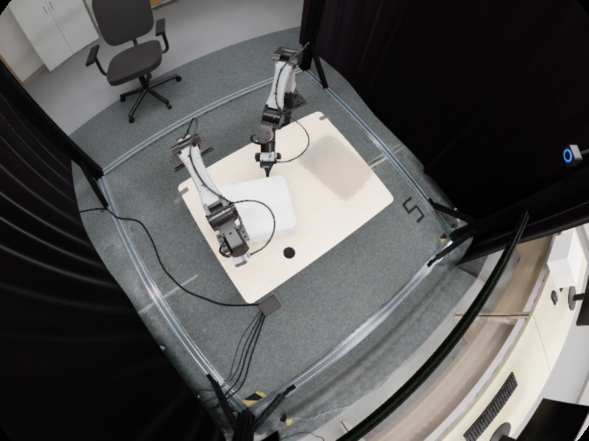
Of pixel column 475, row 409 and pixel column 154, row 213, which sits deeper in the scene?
Pixel column 154, row 213 is more distant.
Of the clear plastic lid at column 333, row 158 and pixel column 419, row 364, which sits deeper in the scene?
Pixel column 419, row 364 is more distant.
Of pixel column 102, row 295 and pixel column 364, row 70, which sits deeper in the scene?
Pixel column 364, row 70 is more distant.
